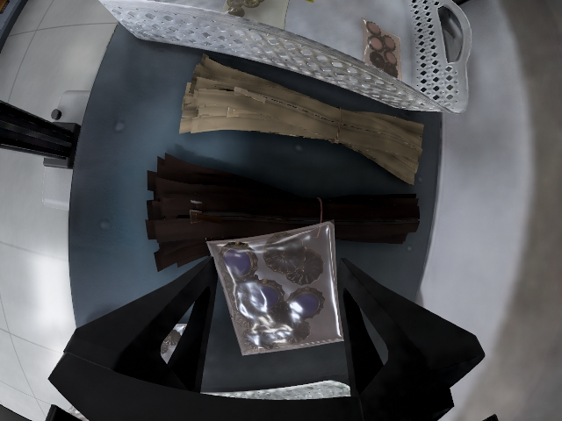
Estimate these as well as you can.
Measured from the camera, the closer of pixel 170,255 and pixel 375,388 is pixel 375,388.
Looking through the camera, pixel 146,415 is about 3.0 centimeters away.
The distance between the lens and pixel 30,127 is 35.7 centimeters.
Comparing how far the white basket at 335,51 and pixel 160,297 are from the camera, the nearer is pixel 160,297.
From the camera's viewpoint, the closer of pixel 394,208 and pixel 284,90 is pixel 284,90.
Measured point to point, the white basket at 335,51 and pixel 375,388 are 16.7 centimeters apart.
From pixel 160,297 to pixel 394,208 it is 21.1 centimeters.
